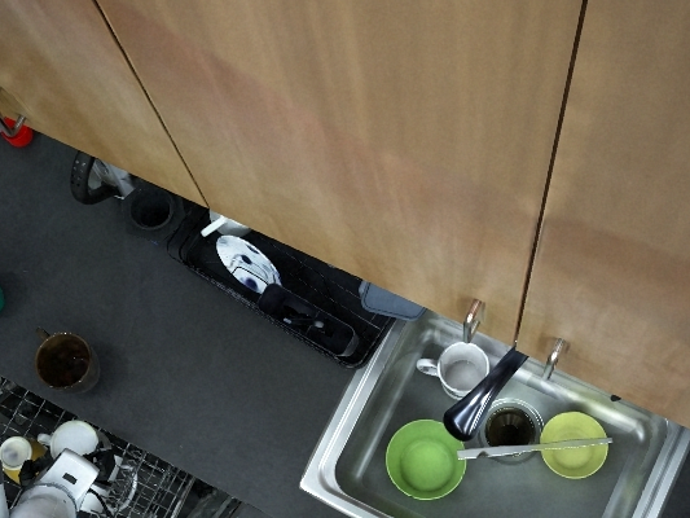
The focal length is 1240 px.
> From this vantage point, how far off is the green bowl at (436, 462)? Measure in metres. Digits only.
2.20
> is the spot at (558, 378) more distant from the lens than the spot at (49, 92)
Yep.
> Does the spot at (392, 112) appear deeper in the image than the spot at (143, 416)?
Nope.
